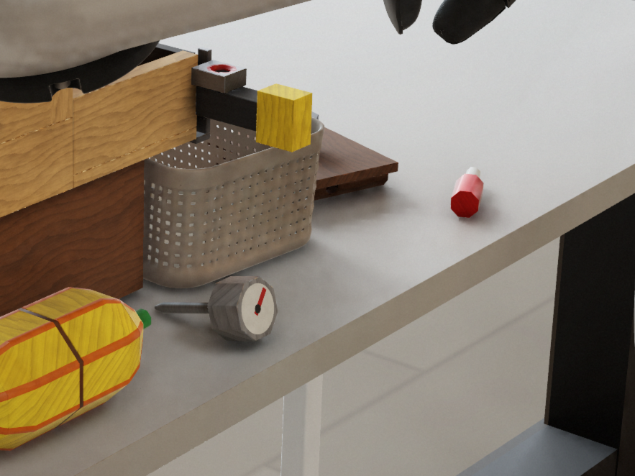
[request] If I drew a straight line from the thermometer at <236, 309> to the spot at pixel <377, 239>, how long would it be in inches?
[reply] 6.0
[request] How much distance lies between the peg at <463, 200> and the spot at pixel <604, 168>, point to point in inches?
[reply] 4.5
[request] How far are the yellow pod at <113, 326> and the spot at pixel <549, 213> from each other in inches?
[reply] 12.5
